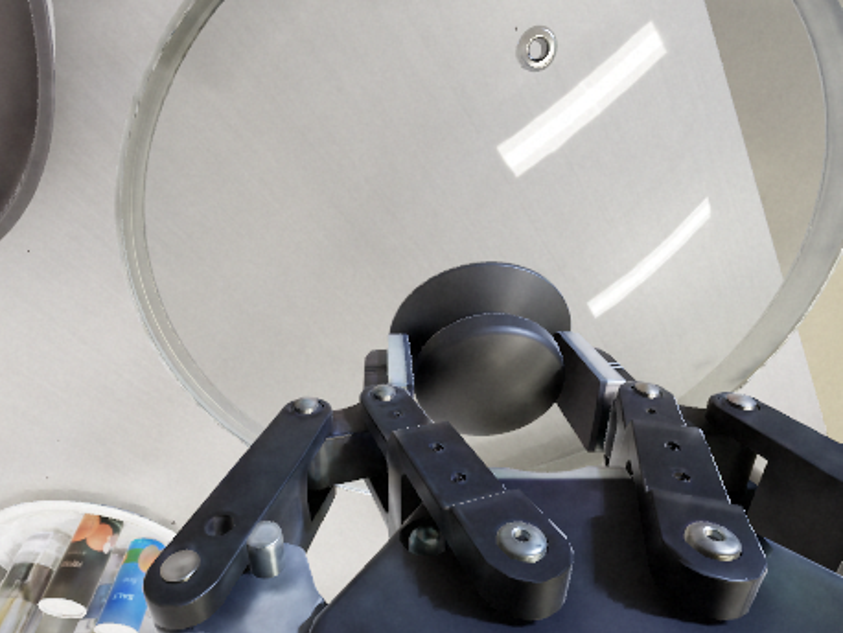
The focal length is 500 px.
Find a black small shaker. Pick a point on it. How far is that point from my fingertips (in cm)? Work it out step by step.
Where the fingertips would meet: pixel (476, 358), depth ≈ 16.8 cm
Black small shaker: pixel (76, 586), depth ≈ 45.3 cm
Forward = object depth − fingertip depth = 45.3 − 16.8 = 28.5 cm
Right of the fingertips ≈ -30.4 cm
Down from the fingertips ≈ 21.0 cm
Straight-line distance = √(forward² + right² + down²) = √(28.5² + (-30.4)² + 21.0²) = 46.7 cm
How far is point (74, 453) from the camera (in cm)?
45.4
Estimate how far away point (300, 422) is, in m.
0.110
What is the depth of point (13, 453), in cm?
45.5
